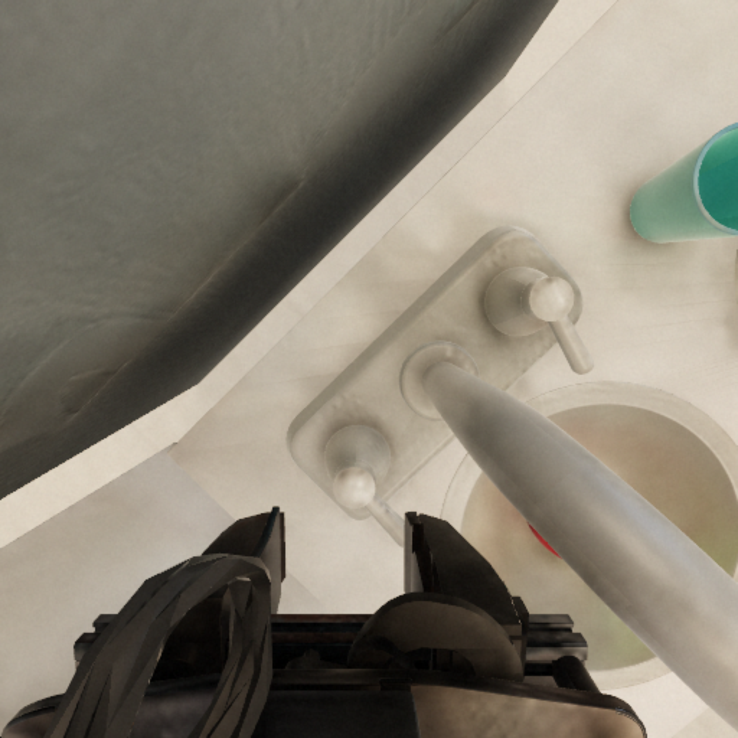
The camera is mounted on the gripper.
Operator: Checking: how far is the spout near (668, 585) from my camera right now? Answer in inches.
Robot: roughly 3.1 inches
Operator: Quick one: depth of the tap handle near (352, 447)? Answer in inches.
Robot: roughly 7.9 inches
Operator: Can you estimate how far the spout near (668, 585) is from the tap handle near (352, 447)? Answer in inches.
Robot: roughly 5.3 inches
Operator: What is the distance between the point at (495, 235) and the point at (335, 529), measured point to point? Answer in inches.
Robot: roughly 6.4 inches
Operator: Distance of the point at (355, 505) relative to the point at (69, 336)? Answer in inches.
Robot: roughly 5.2 inches
